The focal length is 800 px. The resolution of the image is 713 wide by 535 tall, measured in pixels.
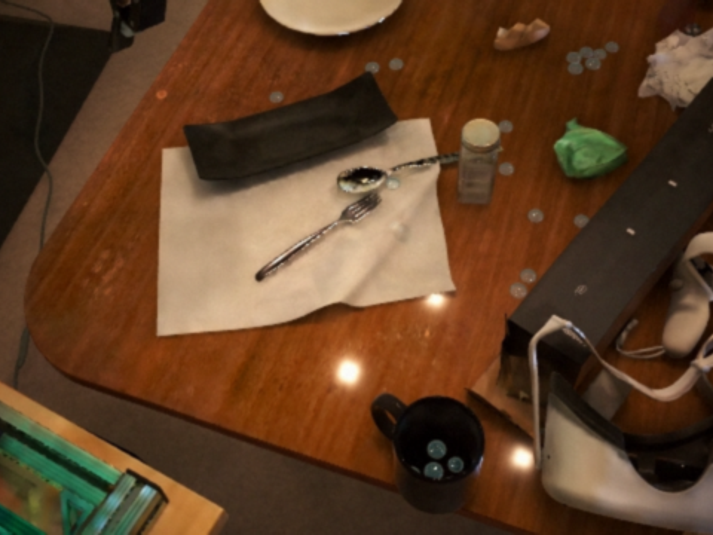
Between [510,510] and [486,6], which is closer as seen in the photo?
[510,510]

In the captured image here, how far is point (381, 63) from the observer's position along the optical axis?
1.11 meters

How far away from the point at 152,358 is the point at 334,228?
26.2 cm

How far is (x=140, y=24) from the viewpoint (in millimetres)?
618

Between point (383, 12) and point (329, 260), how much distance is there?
0.41 metres

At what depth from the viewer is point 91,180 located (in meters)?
1.02

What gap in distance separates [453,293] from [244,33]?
20.68 inches

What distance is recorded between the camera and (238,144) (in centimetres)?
102.6

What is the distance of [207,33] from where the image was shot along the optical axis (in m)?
1.16

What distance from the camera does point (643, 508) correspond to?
0.68 meters

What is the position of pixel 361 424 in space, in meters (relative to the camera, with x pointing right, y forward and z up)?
(0.005, 0.824, -0.162)

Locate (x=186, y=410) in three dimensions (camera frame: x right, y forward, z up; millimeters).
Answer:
(-180, 840, -151)

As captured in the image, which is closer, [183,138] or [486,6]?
[183,138]

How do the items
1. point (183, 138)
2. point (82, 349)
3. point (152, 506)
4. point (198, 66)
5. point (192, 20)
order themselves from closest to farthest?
1. point (152, 506)
2. point (82, 349)
3. point (183, 138)
4. point (198, 66)
5. point (192, 20)

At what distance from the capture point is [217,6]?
3.918ft

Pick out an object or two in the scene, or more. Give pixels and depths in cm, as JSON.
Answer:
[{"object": "white vr headset", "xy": [608, 476], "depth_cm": 68.9}, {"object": "black tray", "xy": [281, 128], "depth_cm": 103.9}, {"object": "long black box", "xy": [626, 231], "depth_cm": 85.8}, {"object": "black mug", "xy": [427, 416], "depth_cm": 76.3}]

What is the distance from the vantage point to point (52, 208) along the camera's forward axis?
6.642 feet

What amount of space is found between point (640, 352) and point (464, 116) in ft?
1.26
